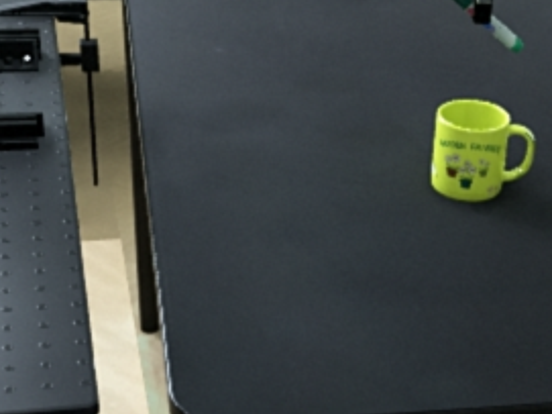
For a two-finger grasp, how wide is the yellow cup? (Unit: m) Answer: 0.12 m
